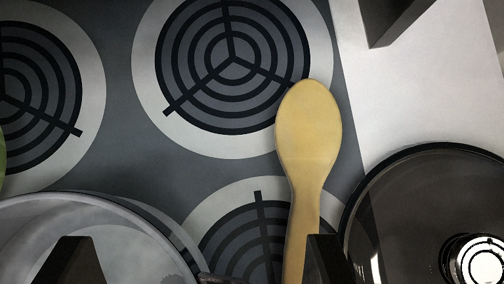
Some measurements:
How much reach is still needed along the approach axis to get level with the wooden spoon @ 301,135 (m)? 0.103 metres
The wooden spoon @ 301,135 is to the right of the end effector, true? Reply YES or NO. YES
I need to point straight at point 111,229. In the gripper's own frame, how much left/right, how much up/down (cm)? 6.3 centimetres to the left; 6.9 centimetres down
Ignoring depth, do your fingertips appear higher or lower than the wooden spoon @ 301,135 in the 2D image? lower
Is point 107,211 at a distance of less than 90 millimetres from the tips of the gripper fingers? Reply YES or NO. NO
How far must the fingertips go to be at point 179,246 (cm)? 5.6 centimetres
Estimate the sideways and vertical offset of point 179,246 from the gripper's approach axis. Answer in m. 0.017 metres to the left; 0.038 metres down
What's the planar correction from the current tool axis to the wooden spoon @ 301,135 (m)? 0.039 metres to the right; 0.026 metres down
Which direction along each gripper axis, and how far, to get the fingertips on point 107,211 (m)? 0.065 metres to the left; 0.060 metres down; 0.081 metres forward
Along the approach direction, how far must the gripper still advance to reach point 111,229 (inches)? 3.0 inches
